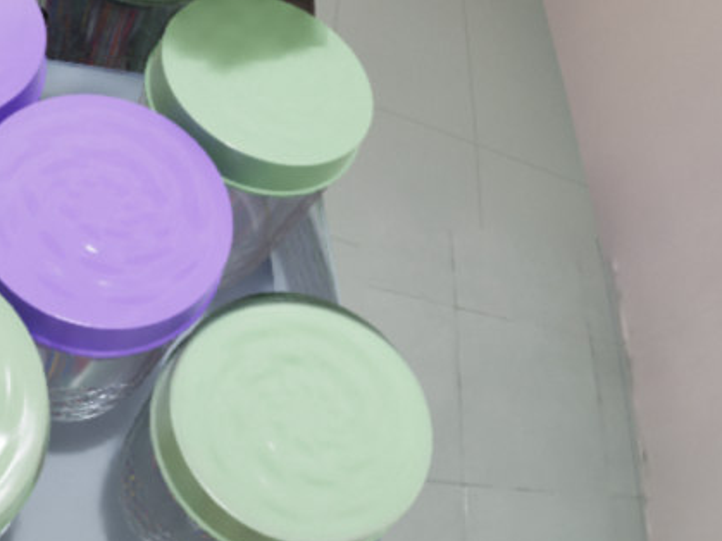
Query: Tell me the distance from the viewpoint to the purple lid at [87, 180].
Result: Around 248 millimeters.
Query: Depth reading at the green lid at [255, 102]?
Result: The camera is 292 millimeters from the green lid at [255, 102].
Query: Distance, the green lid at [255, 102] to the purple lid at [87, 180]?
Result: I'd say 76 millimeters.
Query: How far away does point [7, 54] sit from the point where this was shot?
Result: About 255 millimeters.
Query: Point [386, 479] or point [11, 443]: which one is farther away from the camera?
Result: That's point [386, 479].
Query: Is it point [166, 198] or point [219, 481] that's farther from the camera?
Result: My answer is point [166, 198].
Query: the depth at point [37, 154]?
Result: That's 243 millimeters.
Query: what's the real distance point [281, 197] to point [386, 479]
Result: Estimated: 117 millimeters.
